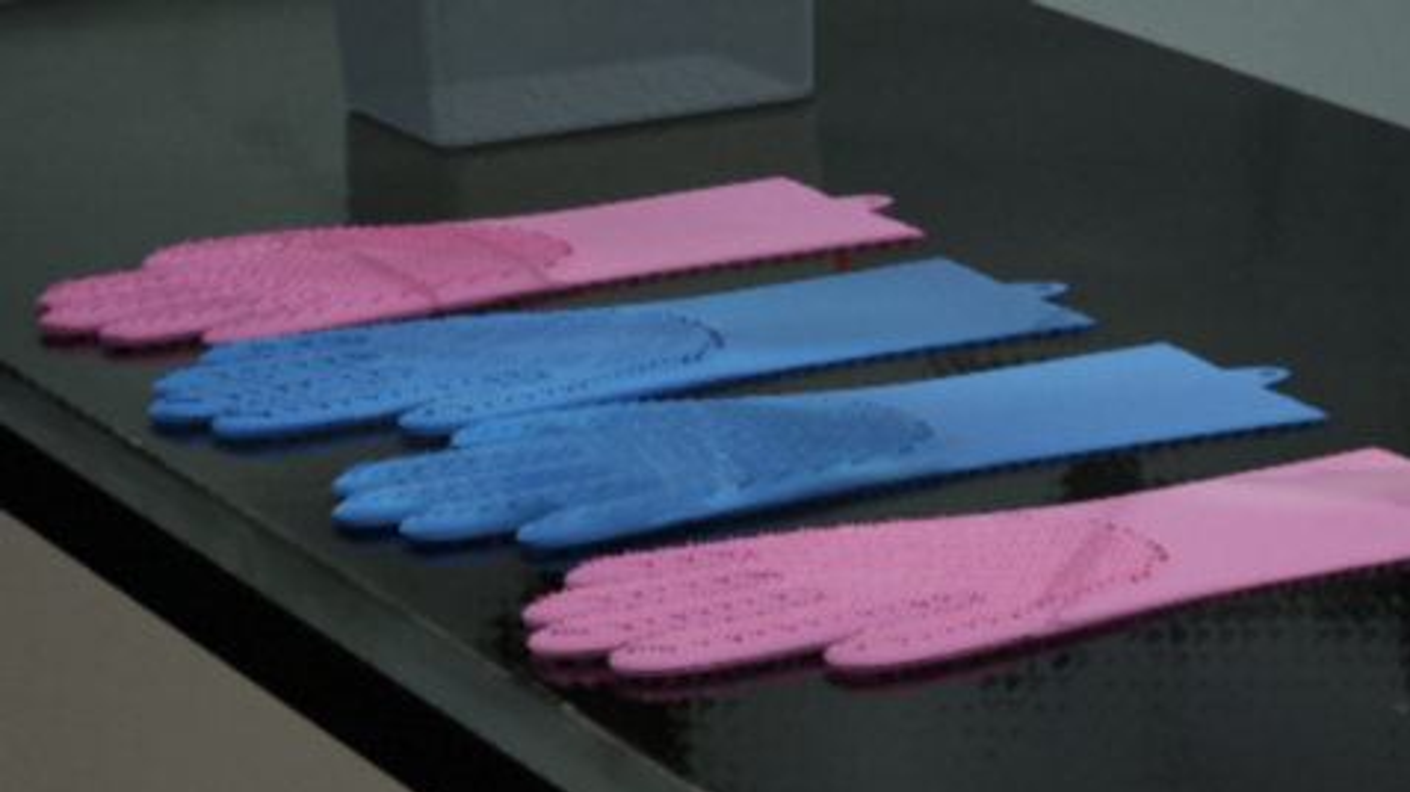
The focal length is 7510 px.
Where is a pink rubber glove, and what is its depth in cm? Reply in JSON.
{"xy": [1083, 568], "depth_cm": 229.2}
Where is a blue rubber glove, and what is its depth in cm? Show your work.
Location: (781, 459)
Edge pixels: (337, 505), (1264, 385)
Size in pixels = sqrt((1264 - 337)^2 + (505 - 385)^2) = 935 px
Physical size: about 32.6 cm
Distance = focal length * physical size / size in pixels = 7510 * 32.6 / 935 = 261.8 cm
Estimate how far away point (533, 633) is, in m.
2.28
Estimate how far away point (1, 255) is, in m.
2.85
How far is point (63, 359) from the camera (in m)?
2.68
